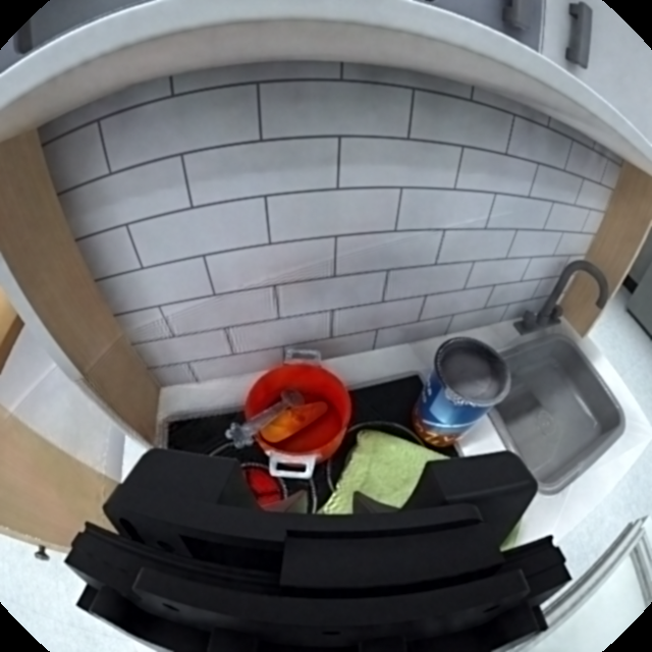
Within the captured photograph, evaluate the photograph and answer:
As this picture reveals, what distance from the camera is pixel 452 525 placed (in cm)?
3.2

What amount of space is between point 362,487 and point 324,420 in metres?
0.07

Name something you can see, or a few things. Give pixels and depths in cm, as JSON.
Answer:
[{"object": "tap spout", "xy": [589, 265], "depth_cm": 25.8}, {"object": "grey spoon", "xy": [243, 433], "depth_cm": 19.5}, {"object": "orange toy food", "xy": [290, 420], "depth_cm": 23.5}]

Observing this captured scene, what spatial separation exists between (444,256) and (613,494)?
1.13 m

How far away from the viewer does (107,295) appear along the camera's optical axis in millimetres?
192

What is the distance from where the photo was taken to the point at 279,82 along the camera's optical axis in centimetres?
12.7

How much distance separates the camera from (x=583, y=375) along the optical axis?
313 millimetres

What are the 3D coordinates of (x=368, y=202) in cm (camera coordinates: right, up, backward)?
(3.1, 9.0, -20.0)

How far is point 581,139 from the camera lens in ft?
0.58

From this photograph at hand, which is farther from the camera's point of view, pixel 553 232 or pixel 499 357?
pixel 553 232

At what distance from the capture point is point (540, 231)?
10.27 inches

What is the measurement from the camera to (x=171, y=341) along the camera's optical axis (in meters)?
0.24

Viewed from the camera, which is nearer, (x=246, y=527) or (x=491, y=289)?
(x=246, y=527)

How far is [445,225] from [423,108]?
0.10 meters

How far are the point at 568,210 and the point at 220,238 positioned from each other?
37.4cm

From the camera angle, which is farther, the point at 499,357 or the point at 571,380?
the point at 571,380

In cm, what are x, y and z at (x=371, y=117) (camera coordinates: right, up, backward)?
(2.9, 13.3, -15.4)

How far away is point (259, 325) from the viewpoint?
10.22 inches
